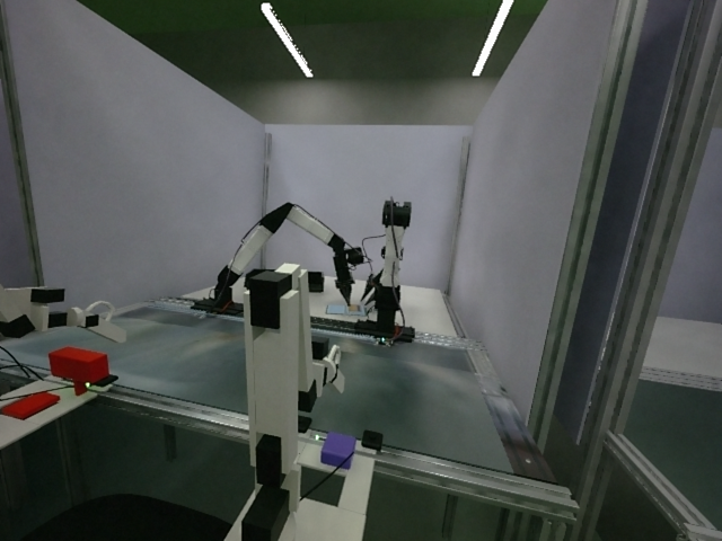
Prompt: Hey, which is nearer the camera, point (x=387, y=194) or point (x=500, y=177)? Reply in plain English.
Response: Point (x=500, y=177) is the nearer one.

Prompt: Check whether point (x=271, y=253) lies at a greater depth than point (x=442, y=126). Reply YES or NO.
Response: YES

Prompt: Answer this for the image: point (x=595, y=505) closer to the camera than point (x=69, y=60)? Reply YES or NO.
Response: YES

